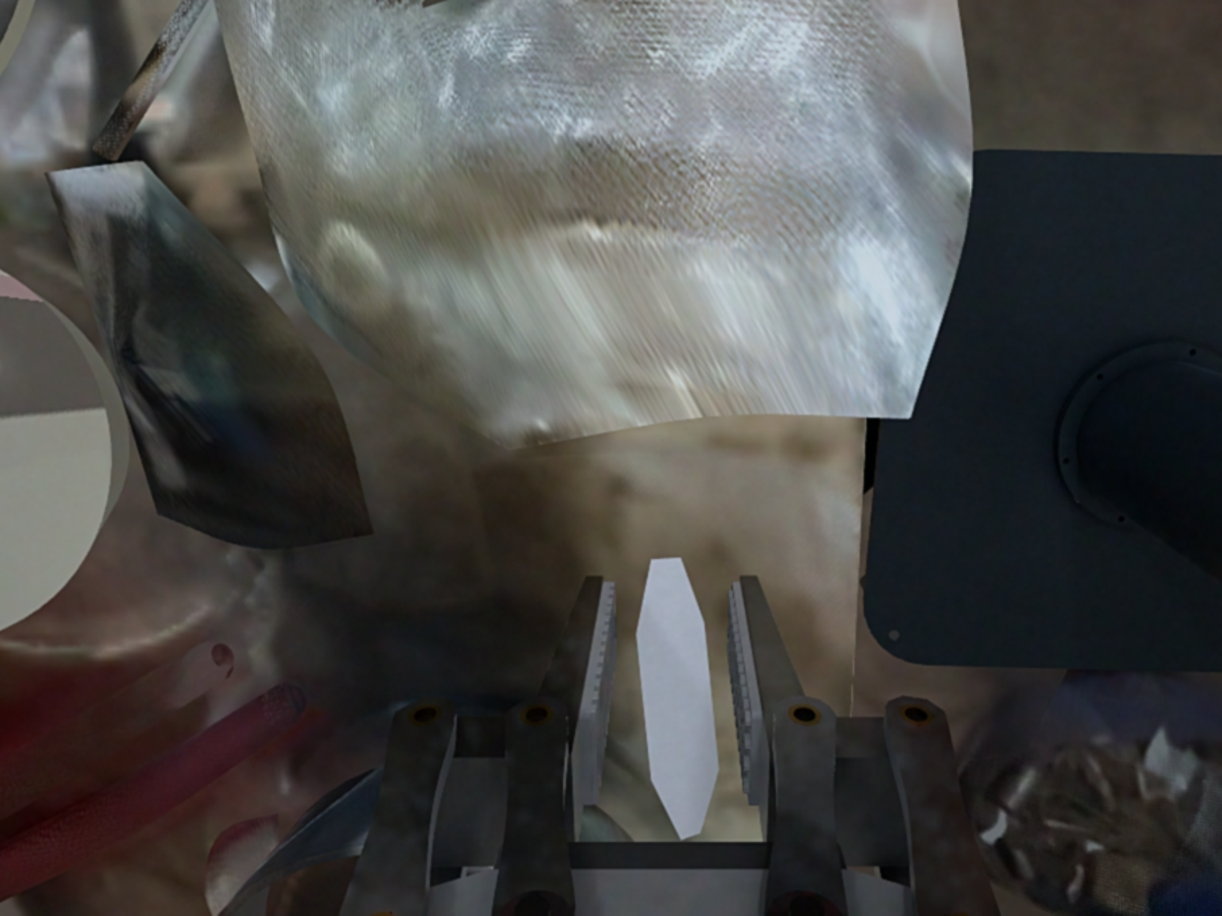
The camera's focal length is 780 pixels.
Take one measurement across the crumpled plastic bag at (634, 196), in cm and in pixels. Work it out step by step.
Real span ≈ 15.2 cm
Opposite edges: (265, 203), (971, 190)
Span in the image = √((971 − 265)² + (203 − 190)²) = 706 px
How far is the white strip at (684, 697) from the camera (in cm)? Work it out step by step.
Real span ≈ 2.0 cm
Opposite edges: (642, 702), (711, 695)
Span in the image = √((711 − 642)² + (702 − 695)²) = 69 px
Depth = focal length × real span / span in the image = 780 × 2.0 / 69 = 22.6 cm
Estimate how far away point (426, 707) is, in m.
0.143
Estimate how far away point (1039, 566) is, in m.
0.807
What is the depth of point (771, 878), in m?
0.108
